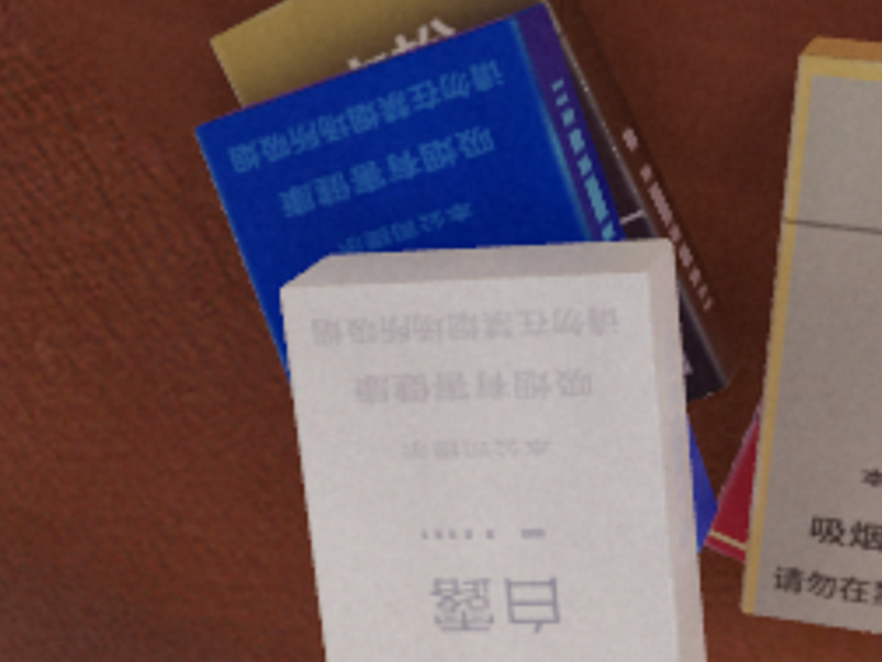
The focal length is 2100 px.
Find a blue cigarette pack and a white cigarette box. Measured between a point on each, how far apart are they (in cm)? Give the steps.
Blue cigarette pack: at (292, 183), depth ≈ 32.7 cm
White cigarette box: at (453, 488), depth ≈ 31.0 cm
Gap across the image ≈ 5.3 cm
Depth gap = 32.7 − 31.0 = 1.7 cm
Straight-line distance = √(gap across the image² + depth gap²) = √(5.3² + 1.7²) = 5.6 cm
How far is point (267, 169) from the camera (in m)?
0.328
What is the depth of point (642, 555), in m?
0.306
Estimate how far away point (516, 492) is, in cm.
30.8
